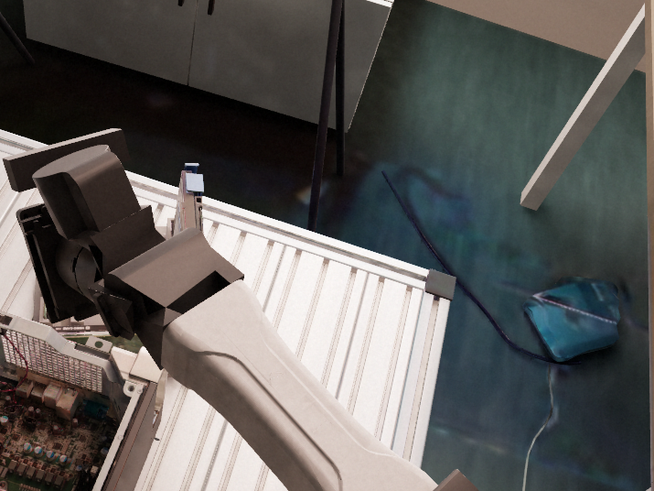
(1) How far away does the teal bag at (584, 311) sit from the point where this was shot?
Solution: about 2.21 m
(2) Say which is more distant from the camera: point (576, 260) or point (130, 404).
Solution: point (576, 260)
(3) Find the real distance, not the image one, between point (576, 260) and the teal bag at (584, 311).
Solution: about 0.21 m
